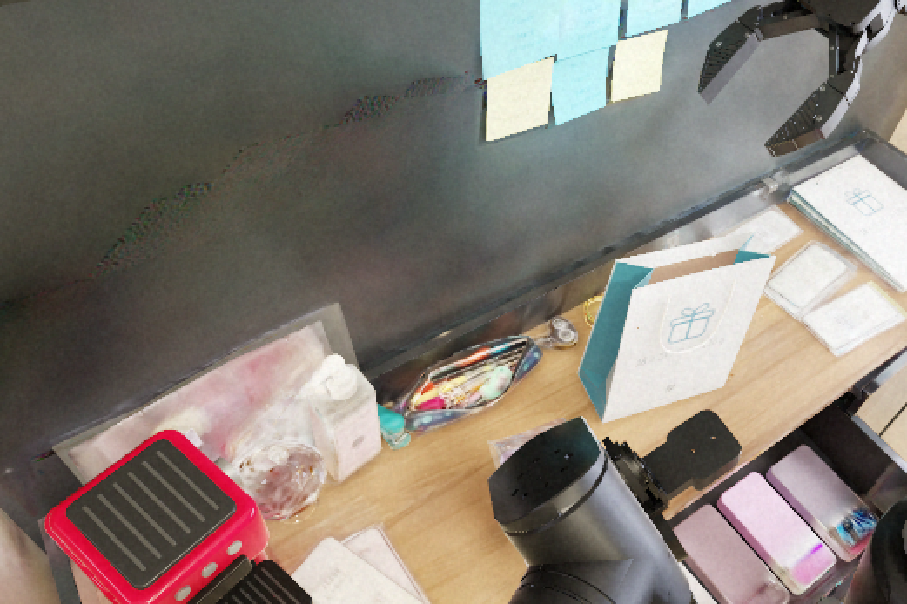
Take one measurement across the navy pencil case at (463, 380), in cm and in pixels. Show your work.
Physical size ≈ 8.4 cm
Edges: (453, 353), (476, 412)
Size in the image = sqrt((476 - 453)^2 + (412 - 353)^2) = 63 px
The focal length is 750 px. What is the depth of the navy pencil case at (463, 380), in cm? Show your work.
Distance from the camera = focal length * physical size / size in the image = 750 * 8.4 / 63 = 100.0 cm
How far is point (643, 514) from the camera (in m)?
0.459
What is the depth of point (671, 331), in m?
0.878
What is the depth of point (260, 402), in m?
0.787
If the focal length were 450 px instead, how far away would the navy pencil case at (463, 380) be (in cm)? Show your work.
Distance from the camera = focal length * physical size / size in the image = 450 * 8.4 / 63 = 60.0 cm
